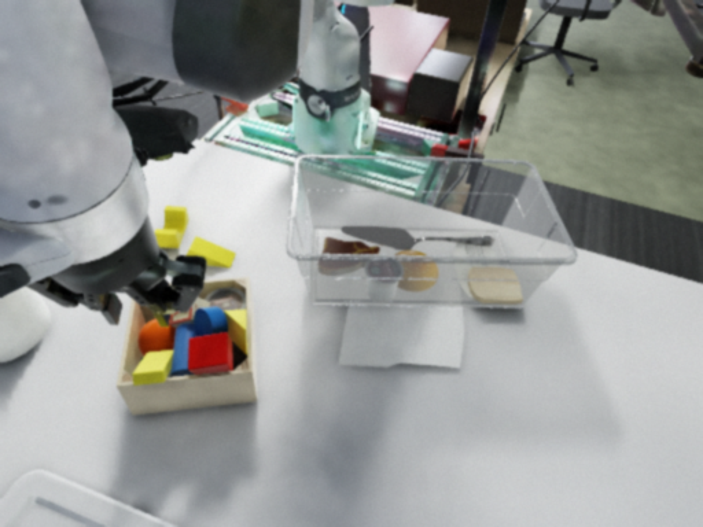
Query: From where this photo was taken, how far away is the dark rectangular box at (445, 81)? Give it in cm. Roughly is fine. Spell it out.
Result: One hundred twelve centimetres.
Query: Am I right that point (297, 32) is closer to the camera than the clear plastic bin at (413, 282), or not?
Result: Yes.
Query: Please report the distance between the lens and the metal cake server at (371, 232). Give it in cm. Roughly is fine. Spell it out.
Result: Seventy-two centimetres.
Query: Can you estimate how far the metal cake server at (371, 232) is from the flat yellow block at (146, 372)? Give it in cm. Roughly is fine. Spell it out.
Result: Thirty-six centimetres.
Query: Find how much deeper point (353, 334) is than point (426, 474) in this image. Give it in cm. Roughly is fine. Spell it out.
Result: Eleven centimetres.
